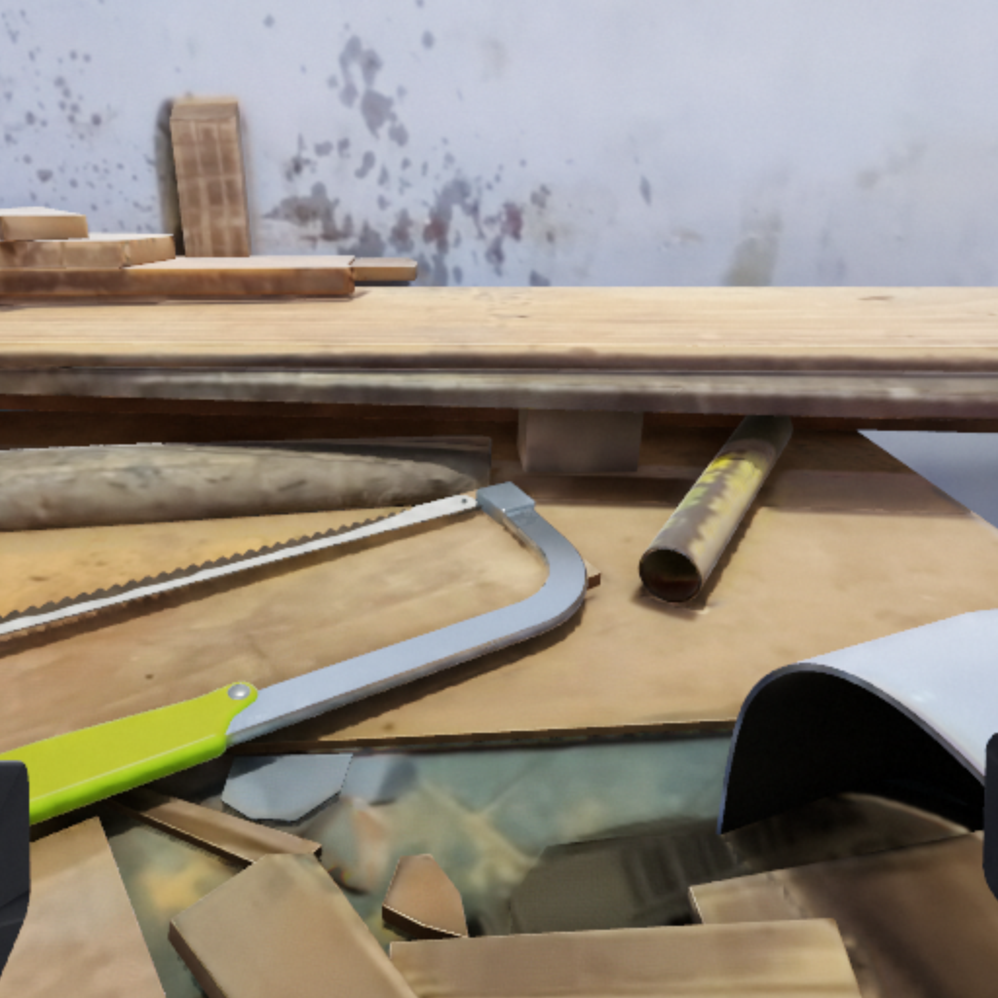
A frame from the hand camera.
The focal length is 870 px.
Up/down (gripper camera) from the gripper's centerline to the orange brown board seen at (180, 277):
Up.
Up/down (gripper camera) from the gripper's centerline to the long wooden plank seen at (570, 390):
Up.
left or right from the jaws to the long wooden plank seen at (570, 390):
Right.
